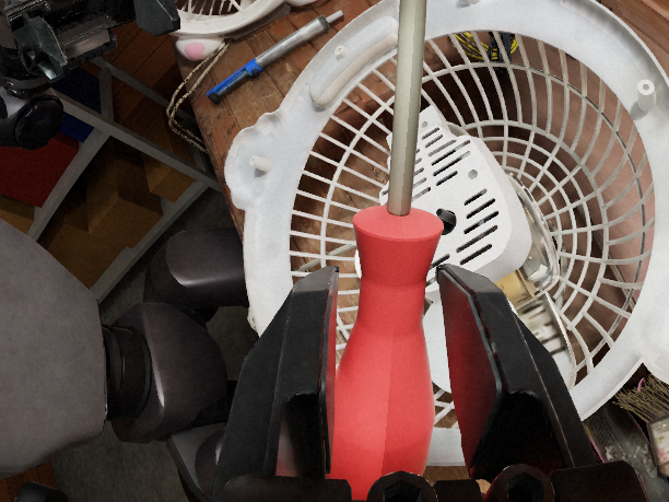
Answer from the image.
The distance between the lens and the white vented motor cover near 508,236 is 0.191 m.
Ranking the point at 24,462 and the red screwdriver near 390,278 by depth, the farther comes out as the point at 24,462.
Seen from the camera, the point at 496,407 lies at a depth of 0.059 m.
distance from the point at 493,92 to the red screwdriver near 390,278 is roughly 0.282 m
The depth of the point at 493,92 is 0.306 m.
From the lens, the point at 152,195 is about 1.480 m away.
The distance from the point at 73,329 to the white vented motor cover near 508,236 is 0.300 m.
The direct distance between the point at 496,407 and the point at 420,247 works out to 0.035 m.
